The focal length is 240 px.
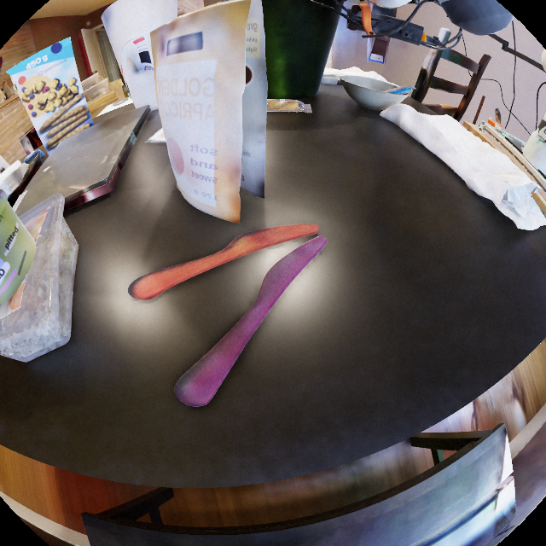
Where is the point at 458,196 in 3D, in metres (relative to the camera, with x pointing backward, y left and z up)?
(-0.264, -0.265, 0.109)

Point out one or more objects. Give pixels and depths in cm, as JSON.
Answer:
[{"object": "snack box", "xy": [55, 110], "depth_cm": 36.6}, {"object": "orange white pouch", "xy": [202, 43], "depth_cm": 10.6}, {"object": "clear plastic food container", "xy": [40, 342], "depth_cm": 13.7}, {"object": "purple knife", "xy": [212, 363], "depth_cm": 15.4}, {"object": "laptop", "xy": [80, 180], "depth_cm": 27.0}, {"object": "white cloth", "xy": [440, 138], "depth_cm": 31.1}]

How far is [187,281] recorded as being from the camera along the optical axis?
0.196 m

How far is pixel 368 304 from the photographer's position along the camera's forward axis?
18.1cm

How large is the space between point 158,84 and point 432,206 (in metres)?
0.327

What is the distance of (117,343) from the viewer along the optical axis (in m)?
0.165

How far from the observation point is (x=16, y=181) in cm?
31.4

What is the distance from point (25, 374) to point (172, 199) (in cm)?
26.2

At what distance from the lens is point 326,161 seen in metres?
0.294

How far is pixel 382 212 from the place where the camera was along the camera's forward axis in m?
0.240

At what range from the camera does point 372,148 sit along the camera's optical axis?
32.3 cm

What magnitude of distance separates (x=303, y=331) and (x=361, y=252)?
0.301 ft

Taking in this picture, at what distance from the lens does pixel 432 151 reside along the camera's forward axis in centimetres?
32.4

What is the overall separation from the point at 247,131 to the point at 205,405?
0.745 ft

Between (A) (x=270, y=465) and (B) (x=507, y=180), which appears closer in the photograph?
(A) (x=270, y=465)

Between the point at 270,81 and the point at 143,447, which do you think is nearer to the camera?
the point at 143,447

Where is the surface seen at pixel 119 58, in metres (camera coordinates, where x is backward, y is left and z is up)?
(-0.337, 0.371, 0.520)
